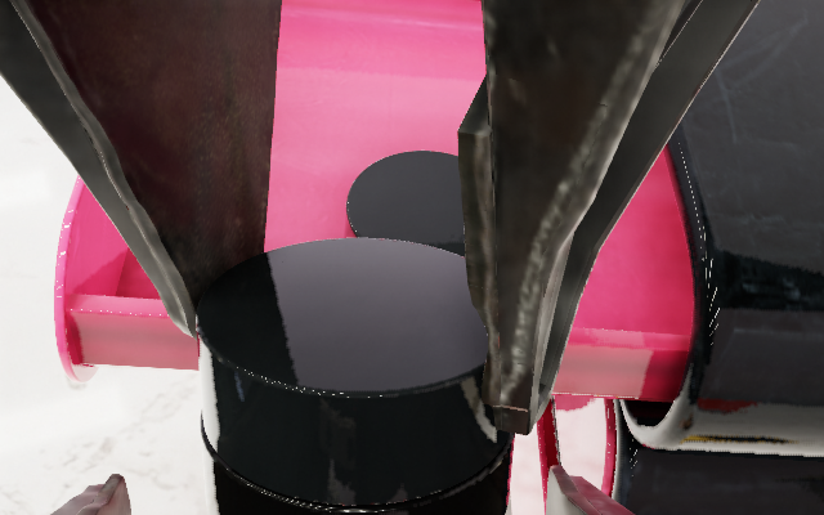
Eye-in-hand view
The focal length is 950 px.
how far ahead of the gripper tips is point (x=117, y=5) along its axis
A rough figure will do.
2 cm in the pointing direction.
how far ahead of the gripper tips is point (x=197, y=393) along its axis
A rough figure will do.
16 cm in the pointing direction.
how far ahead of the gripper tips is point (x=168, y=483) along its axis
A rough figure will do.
12 cm in the pointing direction.
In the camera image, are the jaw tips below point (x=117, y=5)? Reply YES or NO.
YES.
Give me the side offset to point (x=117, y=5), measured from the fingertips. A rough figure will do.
My estimate is 2 cm left.
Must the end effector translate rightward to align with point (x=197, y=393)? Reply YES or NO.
NO
